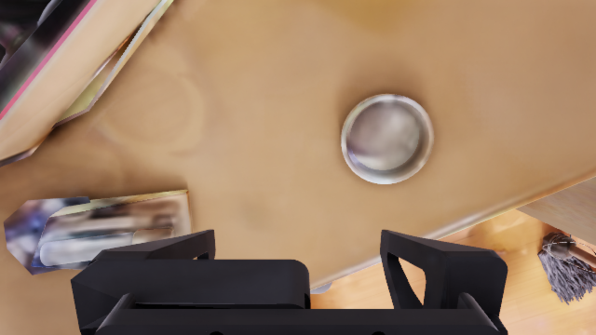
Comparing the round metal container at x=382, y=144 with the string mop at x=564, y=278, the nearer to the camera is the round metal container.
Between the spot at x=517, y=32 and the spot at x=386, y=327, the more distant from the lens is the spot at x=517, y=32.
In camera coordinates, the spot at x=237, y=318 has a depth of 9 cm.
Straight-line distance, the string mop at x=564, y=278 to the spot at x=272, y=104: 130 cm.
